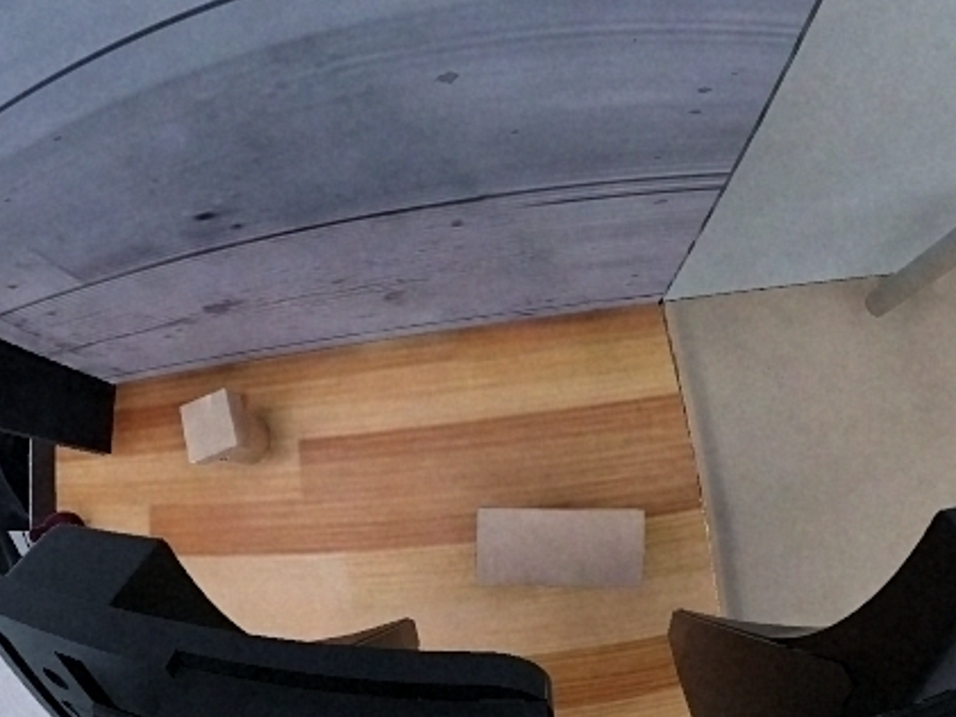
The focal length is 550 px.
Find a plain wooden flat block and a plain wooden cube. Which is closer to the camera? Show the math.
Plain wooden flat block: pixel (566, 550), depth ≈ 18.3 cm
Plain wooden cube: pixel (219, 429), depth ≈ 22.5 cm
Compare the depths: 18.3 < 22.5
Closer to the camera: plain wooden flat block
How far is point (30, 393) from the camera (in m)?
0.205
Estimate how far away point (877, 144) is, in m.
0.147
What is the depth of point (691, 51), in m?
0.108
